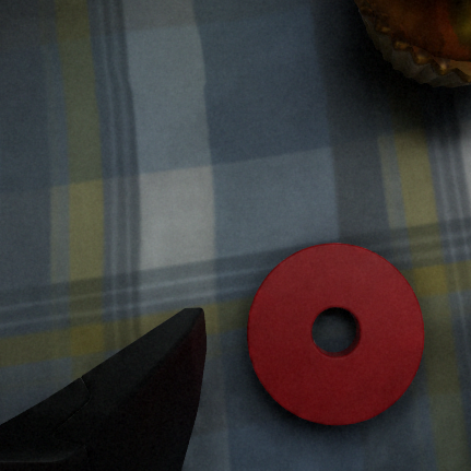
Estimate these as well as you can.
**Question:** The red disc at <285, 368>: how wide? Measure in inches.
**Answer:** 1.7 in.

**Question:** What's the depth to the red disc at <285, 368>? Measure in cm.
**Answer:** 11.7 cm.

